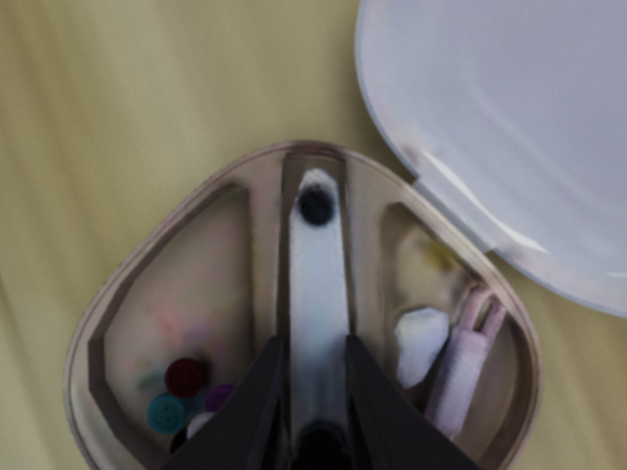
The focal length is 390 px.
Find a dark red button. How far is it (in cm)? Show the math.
Position in the image: (190, 387)
Endpoints: (164, 378), (205, 378)
Span in the image = 205 − 164 = 41 px
True span ≈ 1.2 cm
Distance = focal length × true span / span in the image = 390 × 1.2 / 41 = 11.4 cm
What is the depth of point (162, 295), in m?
0.114
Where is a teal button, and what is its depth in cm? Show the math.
Position in the image: (159, 411)
Endpoints: (158, 432), (175, 396)
Span in the image = √((175 − 158)² + (432 − 396)²) = 40 px
True span ≈ 1.1 cm
Distance = focal length × true span / span in the image = 390 × 1.1 / 40 = 10.7 cm
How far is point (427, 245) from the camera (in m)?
0.116
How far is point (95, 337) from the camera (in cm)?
10.8
